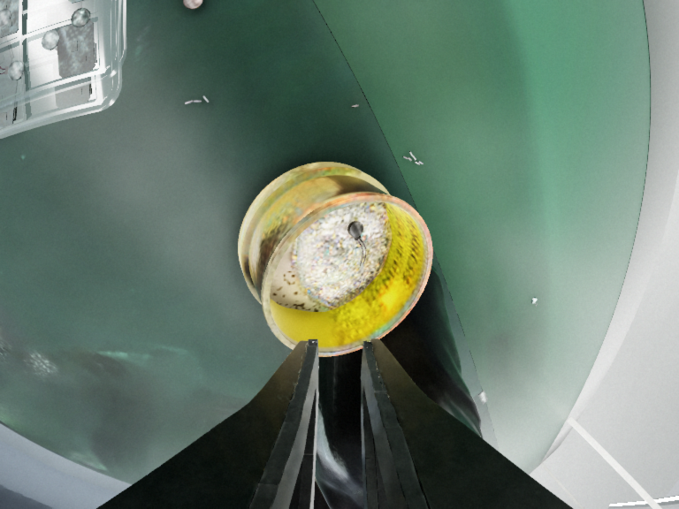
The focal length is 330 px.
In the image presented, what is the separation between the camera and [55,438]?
0.155 metres

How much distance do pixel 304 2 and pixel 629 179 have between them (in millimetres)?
481

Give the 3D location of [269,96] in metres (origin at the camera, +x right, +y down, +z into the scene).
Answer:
(-0.030, -0.068, 0.130)

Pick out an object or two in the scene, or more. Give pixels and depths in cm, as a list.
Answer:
- yellow round container (334, 327): 17.1 cm

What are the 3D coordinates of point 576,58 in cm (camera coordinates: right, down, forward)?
(19.7, -16.3, 19.4)

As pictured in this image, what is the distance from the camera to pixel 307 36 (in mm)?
123

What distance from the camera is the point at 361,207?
0.524ft

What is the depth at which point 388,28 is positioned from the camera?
13.4 centimetres

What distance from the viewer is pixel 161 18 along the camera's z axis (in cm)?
9.5

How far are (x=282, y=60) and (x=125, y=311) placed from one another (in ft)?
0.466

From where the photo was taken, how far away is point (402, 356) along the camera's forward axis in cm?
15.5

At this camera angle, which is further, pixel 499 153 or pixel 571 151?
pixel 571 151

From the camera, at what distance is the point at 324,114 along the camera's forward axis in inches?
5.67

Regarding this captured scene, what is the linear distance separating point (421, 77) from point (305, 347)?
0.476 ft

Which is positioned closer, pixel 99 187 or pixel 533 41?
pixel 99 187

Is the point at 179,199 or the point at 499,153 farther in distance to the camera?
the point at 499,153

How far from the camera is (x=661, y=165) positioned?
408 mm

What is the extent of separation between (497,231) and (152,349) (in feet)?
0.823
